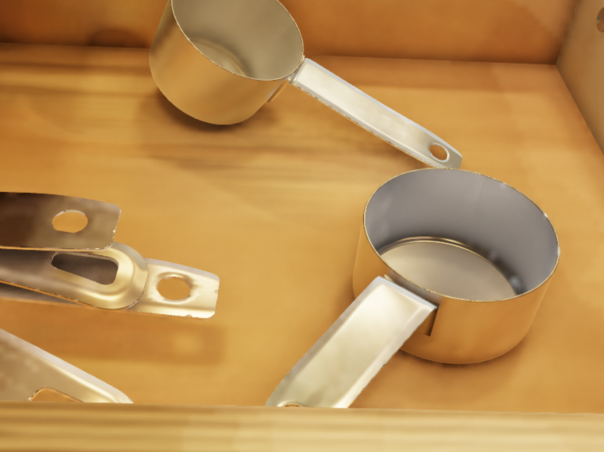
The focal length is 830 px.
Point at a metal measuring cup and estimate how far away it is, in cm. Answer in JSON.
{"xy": [486, 283], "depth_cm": 26.1}
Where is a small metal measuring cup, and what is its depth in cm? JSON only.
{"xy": [222, 55], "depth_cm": 33.6}
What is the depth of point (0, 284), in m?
0.19
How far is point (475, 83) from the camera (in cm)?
35.1
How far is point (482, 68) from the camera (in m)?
0.36
